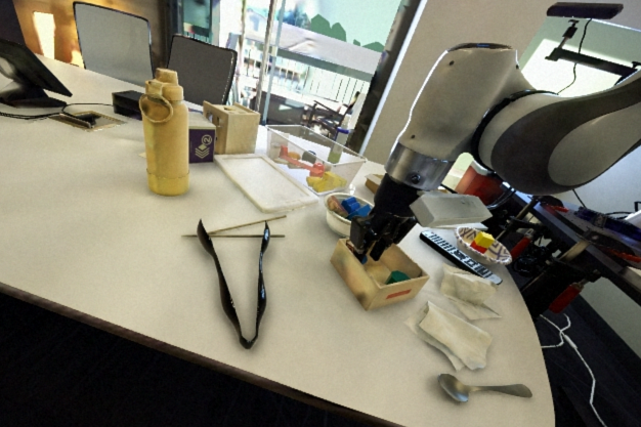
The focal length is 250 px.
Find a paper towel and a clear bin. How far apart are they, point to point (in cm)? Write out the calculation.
Paper towel: at (475, 343), depth ≈ 43.7 cm
Clear bin: at (344, 161), depth ≈ 89.0 cm
Difference in the image plane ≈ 44.9 cm
Depth difference = 89.0 - 43.7 = 45.3 cm
Total distance = sqrt(difference in the image plane^2 + depth difference^2) = sqrt(44.9^2 + 45.3^2) = 63.8 cm
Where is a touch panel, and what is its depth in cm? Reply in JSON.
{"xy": [14, 56], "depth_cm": 76.3}
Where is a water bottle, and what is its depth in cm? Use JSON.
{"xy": [165, 178], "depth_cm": 58.0}
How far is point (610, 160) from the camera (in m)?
0.25
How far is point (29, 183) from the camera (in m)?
0.54
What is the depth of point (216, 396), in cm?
95.1
